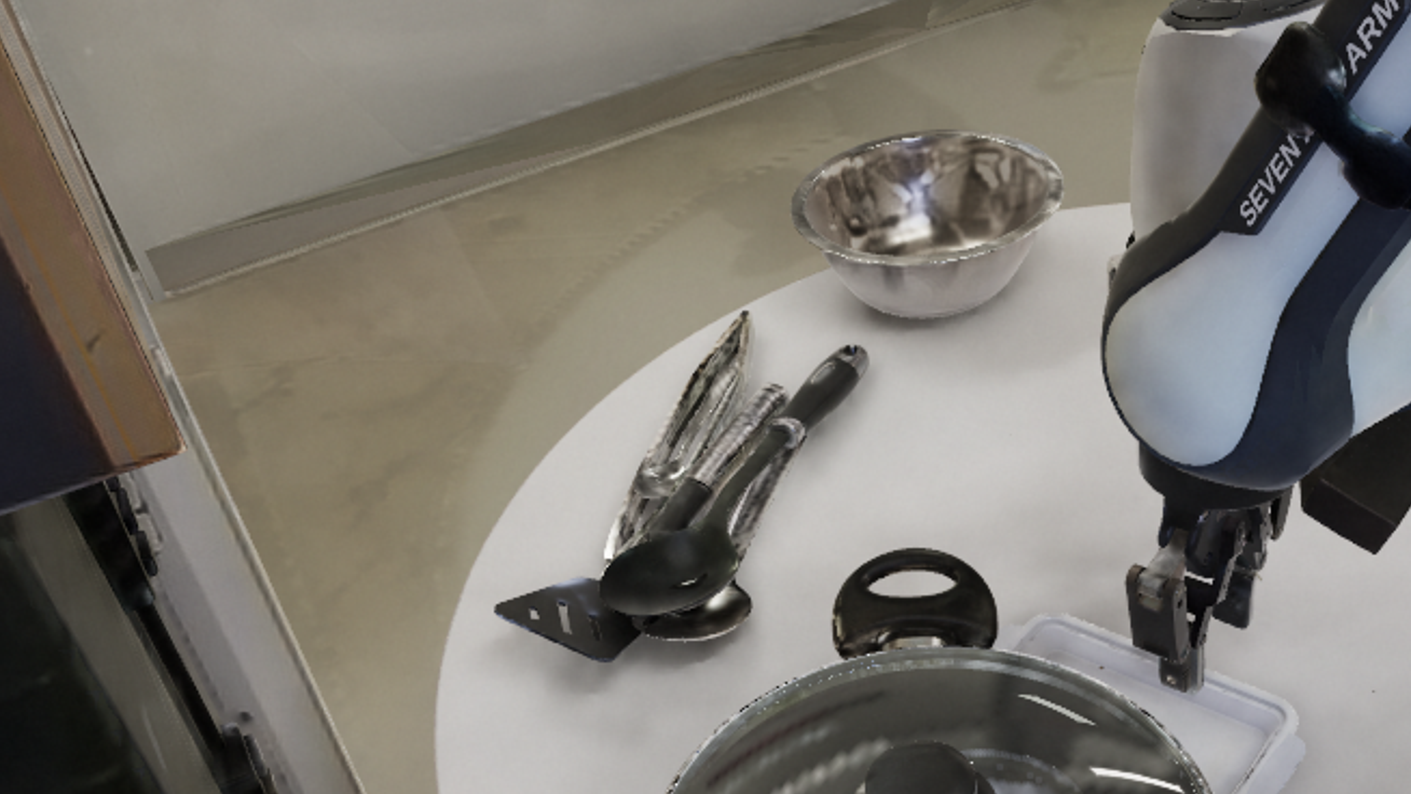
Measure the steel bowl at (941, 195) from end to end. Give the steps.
Actual size ≈ 18.0 cm
Opposite edges: (793, 223), (1043, 223)
Size in pixels = 1043 - 793 = 250 px
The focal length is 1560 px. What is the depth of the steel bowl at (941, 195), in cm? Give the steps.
Depth = focal length * actual size / size in pixels = 1560 * 18.0 / 250 = 112.3 cm
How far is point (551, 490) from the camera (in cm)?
107.7
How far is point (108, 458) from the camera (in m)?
0.80
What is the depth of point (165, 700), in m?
1.11
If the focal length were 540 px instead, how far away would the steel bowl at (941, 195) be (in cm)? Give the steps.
Depth = focal length * actual size / size in pixels = 540 * 18.0 / 250 = 38.9 cm
